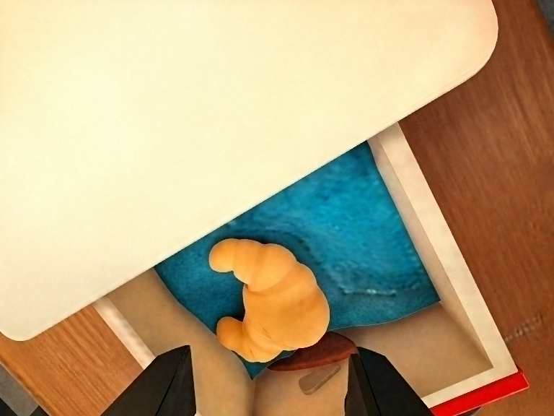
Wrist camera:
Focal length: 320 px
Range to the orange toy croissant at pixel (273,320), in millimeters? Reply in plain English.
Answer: Maybe 128 mm.
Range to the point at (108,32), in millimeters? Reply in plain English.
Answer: Maybe 72 mm.
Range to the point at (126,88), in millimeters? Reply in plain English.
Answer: Maybe 75 mm.
